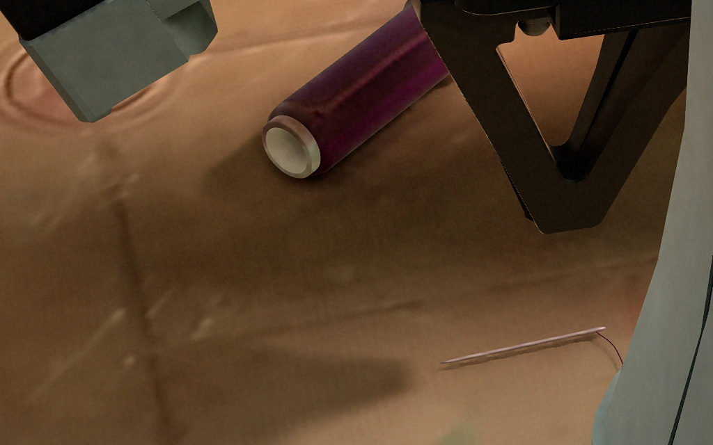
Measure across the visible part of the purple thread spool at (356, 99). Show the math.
Actual span: about 2.0 cm
Endpoints: (329, 66), (380, 129)
Span in the image = sqrt((380 - 329)^2 + (129 - 66)^2) = 81 px
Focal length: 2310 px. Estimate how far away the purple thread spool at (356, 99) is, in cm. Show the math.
Depth = focal length * actual span / span in the image = 2310 * 2.0 / 81 = 57.0 cm
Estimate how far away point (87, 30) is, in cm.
41.6
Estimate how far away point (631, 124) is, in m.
0.460
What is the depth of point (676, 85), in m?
0.453
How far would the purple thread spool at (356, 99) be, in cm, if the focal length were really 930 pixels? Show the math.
Depth = focal length * actual span / span in the image = 930 * 2.0 / 81 = 23.0 cm
